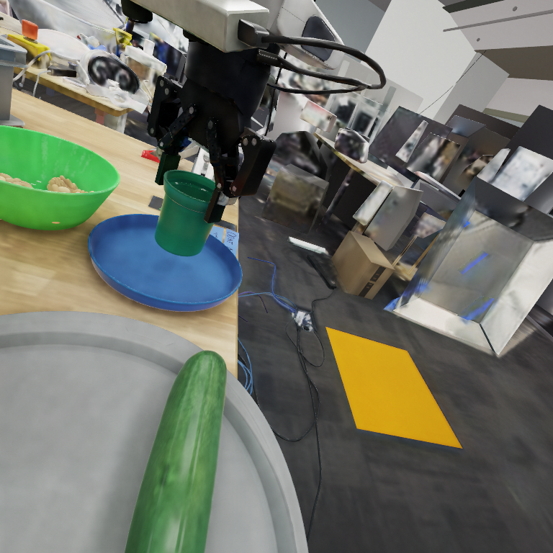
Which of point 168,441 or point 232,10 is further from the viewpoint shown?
point 168,441

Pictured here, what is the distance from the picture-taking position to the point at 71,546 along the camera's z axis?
0.169 m

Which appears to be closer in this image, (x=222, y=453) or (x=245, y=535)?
(x=245, y=535)

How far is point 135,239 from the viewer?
0.412m

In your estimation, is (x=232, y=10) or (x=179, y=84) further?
(x=179, y=84)

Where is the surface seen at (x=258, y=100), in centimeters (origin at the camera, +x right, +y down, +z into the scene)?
(-1.6, -16.4, 28.9)

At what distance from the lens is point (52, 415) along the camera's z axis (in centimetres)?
21.3

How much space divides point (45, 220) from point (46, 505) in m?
0.274

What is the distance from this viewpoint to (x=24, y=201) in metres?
0.304

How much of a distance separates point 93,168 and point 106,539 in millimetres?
405

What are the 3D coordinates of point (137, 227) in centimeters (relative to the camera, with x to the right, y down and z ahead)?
(-19.3, -6.8, 43.1)

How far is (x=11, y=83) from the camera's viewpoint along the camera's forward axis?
47.9cm

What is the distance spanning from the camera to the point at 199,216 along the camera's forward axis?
1.109 ft

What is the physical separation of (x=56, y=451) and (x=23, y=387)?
54 millimetres

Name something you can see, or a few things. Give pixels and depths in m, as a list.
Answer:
- blue plate [152,277]: 0.366 m
- dark green cup [176,234]: 0.347 m
- big green cucumber [191,450]: 0.191 m

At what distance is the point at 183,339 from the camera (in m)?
0.299

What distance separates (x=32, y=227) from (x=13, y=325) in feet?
0.487

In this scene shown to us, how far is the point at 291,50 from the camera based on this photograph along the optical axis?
288 millimetres
